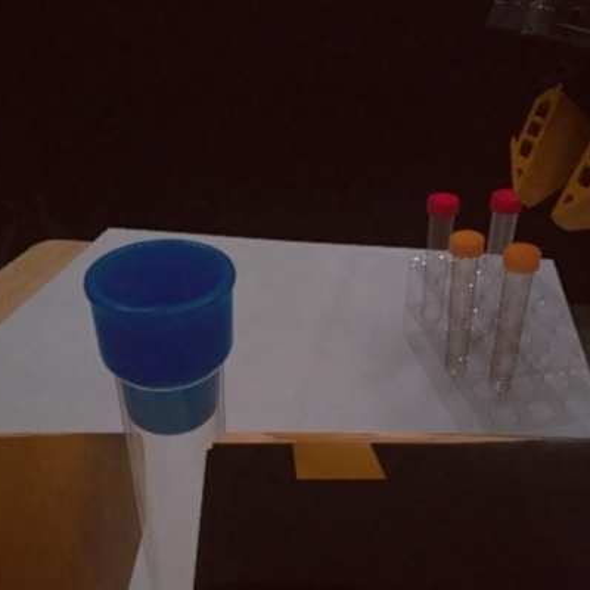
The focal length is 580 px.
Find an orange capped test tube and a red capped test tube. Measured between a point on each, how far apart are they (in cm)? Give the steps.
Orange capped test tube: at (459, 283), depth ≈ 38.1 cm
Red capped test tube: at (440, 248), depth ≈ 42.0 cm
Offset across the image ≈ 2.6 cm
Depth offset = 42.0 - 38.1 = 3.9 cm
Distance = √(offset across the image² + depth offset²) = √(2.6² + 3.9²) = 4.7 cm
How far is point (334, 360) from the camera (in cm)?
45.9
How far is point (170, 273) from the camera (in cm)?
7.1
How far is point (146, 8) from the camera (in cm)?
134.3
